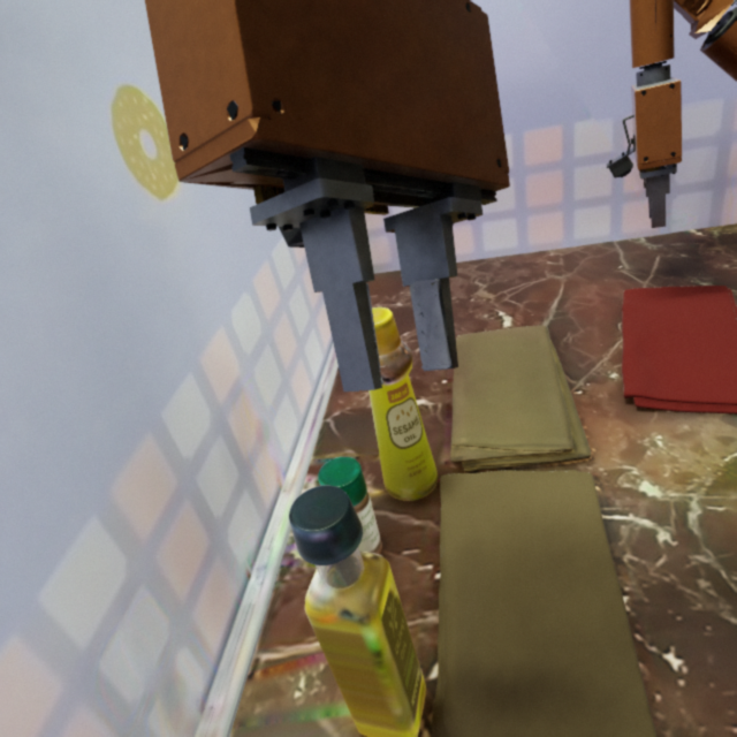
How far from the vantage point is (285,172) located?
180 millimetres

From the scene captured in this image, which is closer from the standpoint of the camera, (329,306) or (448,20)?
(329,306)

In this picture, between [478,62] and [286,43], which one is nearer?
[286,43]

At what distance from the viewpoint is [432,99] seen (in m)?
0.23

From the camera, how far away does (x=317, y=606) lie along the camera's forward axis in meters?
0.30

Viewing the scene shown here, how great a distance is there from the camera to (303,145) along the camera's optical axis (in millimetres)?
172

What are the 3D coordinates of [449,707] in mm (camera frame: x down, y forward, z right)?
(220, 367, 53)

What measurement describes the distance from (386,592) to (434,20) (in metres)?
0.28

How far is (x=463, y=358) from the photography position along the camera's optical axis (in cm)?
71.0

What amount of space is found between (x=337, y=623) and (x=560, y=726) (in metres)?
0.17

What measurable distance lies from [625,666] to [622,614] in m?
0.04

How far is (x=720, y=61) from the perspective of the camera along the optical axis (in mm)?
659

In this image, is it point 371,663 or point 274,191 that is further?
point 371,663

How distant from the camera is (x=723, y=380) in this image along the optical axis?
0.59 metres

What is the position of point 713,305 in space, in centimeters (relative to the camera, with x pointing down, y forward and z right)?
(-7.8, 70.1, 42.8)

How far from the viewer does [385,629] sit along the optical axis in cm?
31.0

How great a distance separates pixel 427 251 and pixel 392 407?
257mm
